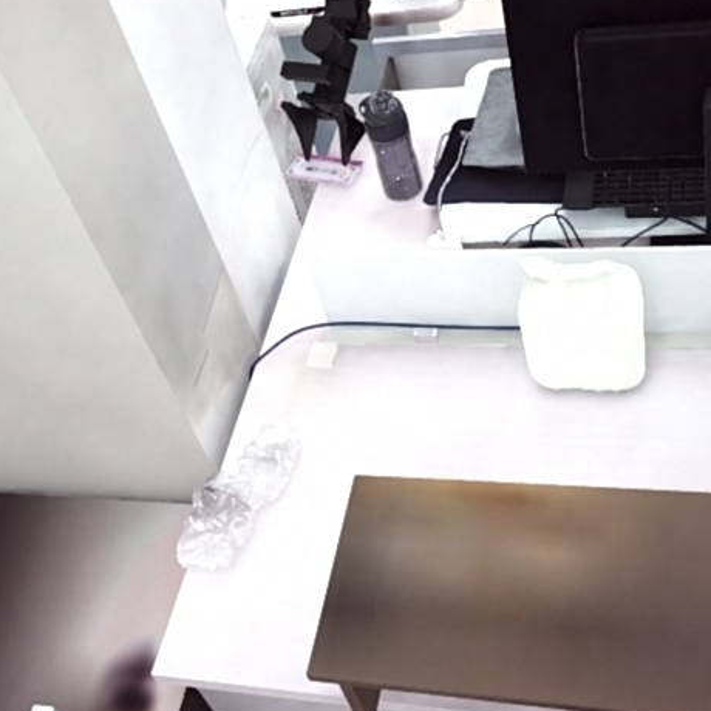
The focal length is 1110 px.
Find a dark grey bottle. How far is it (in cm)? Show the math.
Pixel: (394, 175)
Edge pixels: (377, 172), (418, 161)
Apparent span = √((418 − 377)² + (172 − 161)²) = 42 px
Physical span ≈ 7.0 cm
Distance from the camera = focal length × physical span ÷ apparent span = 1110 × 7.0 ÷ 42 = 185.0 cm
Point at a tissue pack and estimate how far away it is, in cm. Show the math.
Pixel: (572, 322)
Edge pixels: (519, 323), (642, 323)
Apparent span = 642 − 519 = 123 px
Physical span ≈ 15.3 cm
Distance from the camera = focal length × physical span ÷ apparent span = 1110 × 15.3 ÷ 123 = 138.1 cm
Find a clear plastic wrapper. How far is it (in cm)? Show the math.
Pixel: (261, 462)
Edge pixels: (186, 567), (284, 422)
Apparent span = √((284 − 186)² + (567 − 422)²) = 175 px
Physical span ≈ 24.7 cm
Distance from the camera = focal length × physical span ÷ apparent span = 1110 × 24.7 ÷ 175 = 156.7 cm
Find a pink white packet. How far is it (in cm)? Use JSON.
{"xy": [300, 167], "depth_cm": 198.6}
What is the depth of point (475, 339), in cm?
160.2
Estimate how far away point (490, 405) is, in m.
1.514
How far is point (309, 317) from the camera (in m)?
1.718
